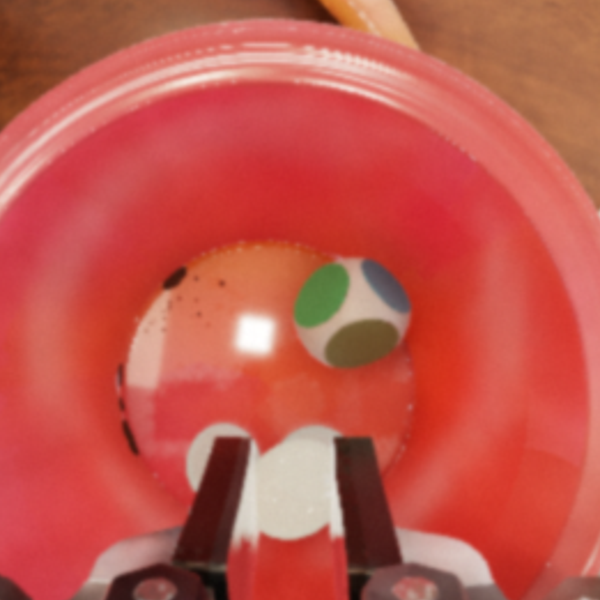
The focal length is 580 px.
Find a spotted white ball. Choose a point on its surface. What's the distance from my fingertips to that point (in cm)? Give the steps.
Where the fingertips would meet: pixel (295, 484), depth ≈ 10.5 cm
Spotted white ball: pixel (362, 325), depth ≈ 11.8 cm
Forward = object depth - fingertip depth = 11.8 - 10.5 = 1.3 cm
Right of the fingertips ≈ 1.3 cm
Down from the fingertips ≈ -3.0 cm
Distance = √(forward² + right² + down²) = √(1.3² + 1.3² + (-3.0)²) = 3.5 cm
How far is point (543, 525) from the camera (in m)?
0.109
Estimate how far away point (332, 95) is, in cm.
9.3
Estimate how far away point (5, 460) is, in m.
0.112
